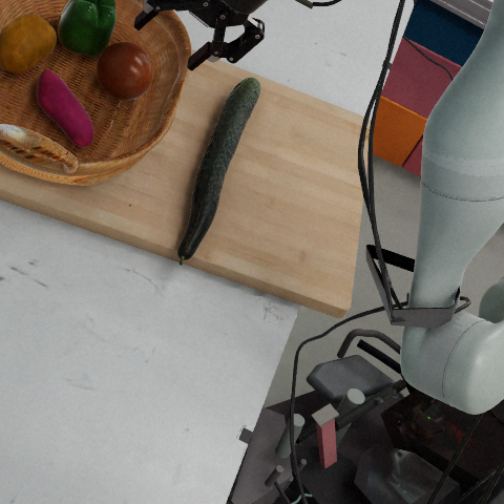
1. Would a ruler show the brown mushroom located at (x=133, y=64) as wider than 0.031 m?
[A] Yes
[B] No
A
2. Can I get the width of the yellow brown potato located at (x=16, y=38)?
[A] 0.08 m
[B] 0.05 m
A
3. How far off is the yellow brown potato located at (x=16, y=38) from the magenta sweet potato located at (x=50, y=98)?
[A] 0.04 m
[B] 0.02 m
[C] 0.09 m
C
4. How about the magenta sweet potato located at (x=50, y=98), does it exceed 0.06 m across?
[A] No
[B] Yes
A
